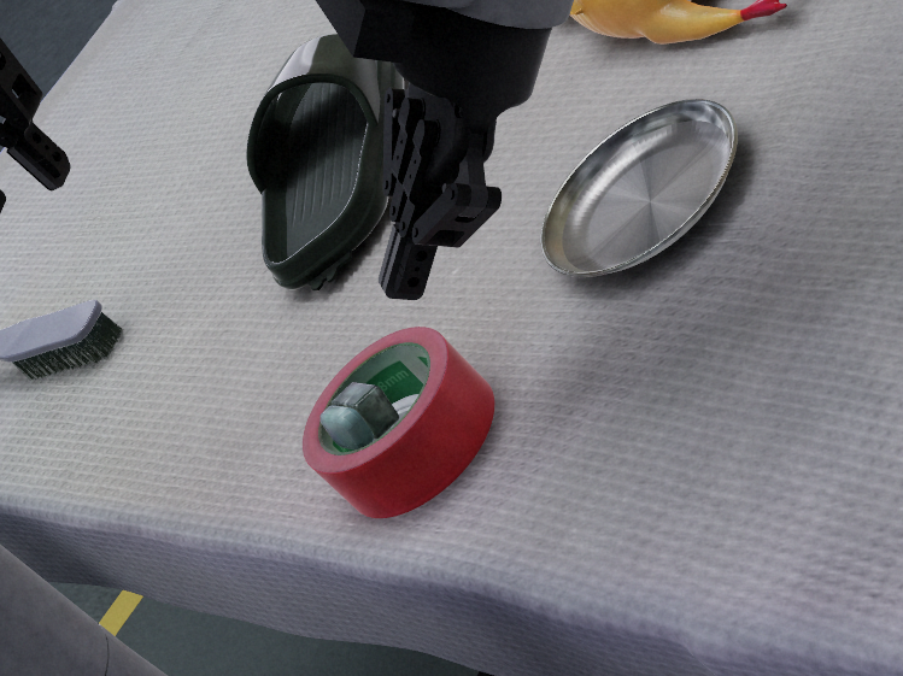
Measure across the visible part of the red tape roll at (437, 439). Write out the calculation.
Physical span ~ 10.1 cm
Opposite edges: (334, 488), (464, 358)
Span in the image = sqrt((464 - 334)**2 + (488 - 358)**2) = 184 px
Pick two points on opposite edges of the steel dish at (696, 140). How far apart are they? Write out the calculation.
Physical span ~ 13.7 cm
Opposite edges: (550, 266), (730, 112)
Span in the image = sqrt((730 - 550)**2 + (266 - 112)**2) = 237 px
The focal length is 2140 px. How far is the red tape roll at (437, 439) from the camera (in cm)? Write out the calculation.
Depth = focal length * physical span / span in the image = 2140 * 10.1 / 184 = 117.5 cm
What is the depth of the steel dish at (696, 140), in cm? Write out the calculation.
Depth = focal length * physical span / span in the image = 2140 * 13.7 / 237 = 123.7 cm
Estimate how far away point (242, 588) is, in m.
1.323
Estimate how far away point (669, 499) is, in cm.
105.1
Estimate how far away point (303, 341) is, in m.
1.384
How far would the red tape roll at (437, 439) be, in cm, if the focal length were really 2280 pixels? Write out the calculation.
Depth = focal length * physical span / span in the image = 2280 * 10.1 / 184 = 125.2 cm
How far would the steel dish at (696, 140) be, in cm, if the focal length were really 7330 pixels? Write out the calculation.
Depth = focal length * physical span / span in the image = 7330 * 13.7 / 237 = 423.7 cm
